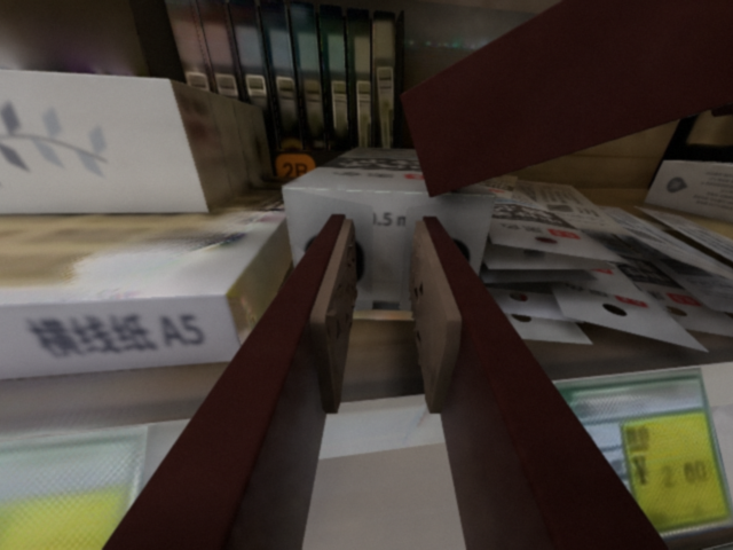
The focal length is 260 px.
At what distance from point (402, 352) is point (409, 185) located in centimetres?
4.9

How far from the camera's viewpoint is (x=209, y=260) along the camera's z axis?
0.270 feet

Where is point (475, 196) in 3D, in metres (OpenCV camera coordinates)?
(0.030, -0.021, 0.068)

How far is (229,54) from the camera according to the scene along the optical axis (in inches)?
8.17

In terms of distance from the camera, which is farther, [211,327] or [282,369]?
[211,327]

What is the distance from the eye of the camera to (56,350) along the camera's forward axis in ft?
0.231

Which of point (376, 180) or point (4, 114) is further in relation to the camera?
point (4, 114)

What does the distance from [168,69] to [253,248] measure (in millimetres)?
227

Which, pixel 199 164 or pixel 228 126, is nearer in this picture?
pixel 199 164

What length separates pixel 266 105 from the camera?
22.4 cm

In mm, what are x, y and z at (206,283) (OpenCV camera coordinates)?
(-39, 2, 70)

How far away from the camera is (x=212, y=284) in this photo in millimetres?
69

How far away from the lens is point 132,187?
12.4 cm

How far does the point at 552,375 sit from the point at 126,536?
8.3 cm

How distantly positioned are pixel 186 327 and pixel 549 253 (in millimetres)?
105

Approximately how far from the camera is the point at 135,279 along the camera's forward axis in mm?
73

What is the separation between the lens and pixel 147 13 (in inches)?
8.03
